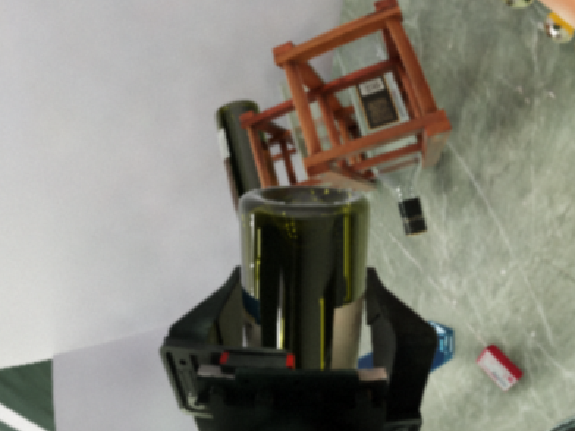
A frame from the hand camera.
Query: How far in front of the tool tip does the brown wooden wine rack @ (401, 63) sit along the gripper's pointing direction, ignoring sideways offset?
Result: 18.9 centimetres
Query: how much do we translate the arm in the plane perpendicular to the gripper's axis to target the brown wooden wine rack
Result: 10.6 centimetres to the right, then 17.2 centimetres up
